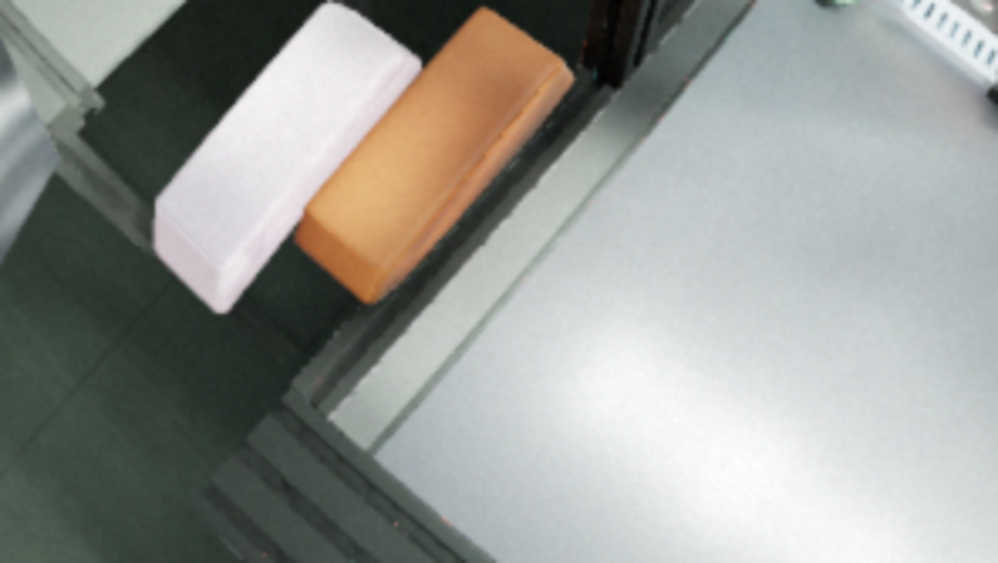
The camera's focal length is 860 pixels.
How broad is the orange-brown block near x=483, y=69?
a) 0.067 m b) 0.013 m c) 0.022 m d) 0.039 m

a)

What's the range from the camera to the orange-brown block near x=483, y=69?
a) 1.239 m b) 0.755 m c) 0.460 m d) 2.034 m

c)

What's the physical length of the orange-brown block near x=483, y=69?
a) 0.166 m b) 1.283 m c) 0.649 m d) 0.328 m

a)

